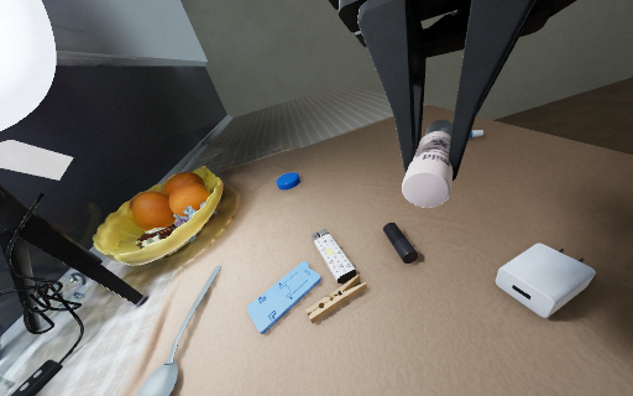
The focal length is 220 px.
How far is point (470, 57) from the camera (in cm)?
8.0
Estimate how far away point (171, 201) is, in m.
0.397
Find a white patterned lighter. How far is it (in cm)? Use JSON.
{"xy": [327, 244], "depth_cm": 27.3}
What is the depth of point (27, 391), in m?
0.215
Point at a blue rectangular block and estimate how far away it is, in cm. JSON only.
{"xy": [304, 277], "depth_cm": 24.6}
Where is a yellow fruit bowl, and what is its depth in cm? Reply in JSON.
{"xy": [116, 227], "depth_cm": 40.1}
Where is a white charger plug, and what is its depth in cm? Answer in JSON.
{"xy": [564, 276], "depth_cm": 16.4}
